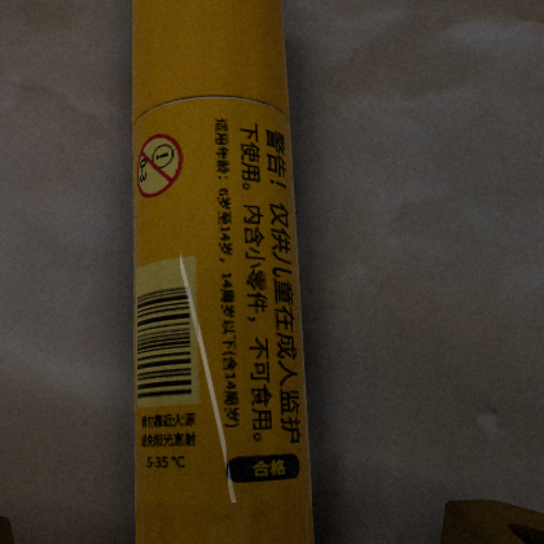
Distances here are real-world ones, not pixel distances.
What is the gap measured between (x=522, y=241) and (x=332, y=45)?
0.161ft

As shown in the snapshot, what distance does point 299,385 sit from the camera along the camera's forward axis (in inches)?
4.04

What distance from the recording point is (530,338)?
0.125 m

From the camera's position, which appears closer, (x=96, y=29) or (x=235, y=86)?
(x=235, y=86)

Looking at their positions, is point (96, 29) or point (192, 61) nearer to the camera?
point (192, 61)

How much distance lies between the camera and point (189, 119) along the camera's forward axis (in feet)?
0.339

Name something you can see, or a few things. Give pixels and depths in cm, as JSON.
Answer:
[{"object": "yellow cylinder", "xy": [214, 43], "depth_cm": 10.6}, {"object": "yellow glue stick", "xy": [214, 503], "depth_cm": 9.2}]

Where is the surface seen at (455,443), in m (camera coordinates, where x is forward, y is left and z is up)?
(0.120, -0.030, -0.028)

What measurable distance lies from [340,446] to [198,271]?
41 millimetres

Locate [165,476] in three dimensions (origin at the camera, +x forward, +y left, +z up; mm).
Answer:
(95, 14, -27)

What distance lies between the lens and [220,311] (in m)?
0.097

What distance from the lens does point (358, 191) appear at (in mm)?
129

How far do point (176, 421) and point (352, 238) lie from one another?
1.91 inches

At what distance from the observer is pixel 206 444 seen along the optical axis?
0.307ft

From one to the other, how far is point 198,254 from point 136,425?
0.084 ft

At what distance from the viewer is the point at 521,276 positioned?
12.7 cm

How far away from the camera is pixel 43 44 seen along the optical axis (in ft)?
0.434

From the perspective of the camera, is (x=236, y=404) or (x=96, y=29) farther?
(x=96, y=29)
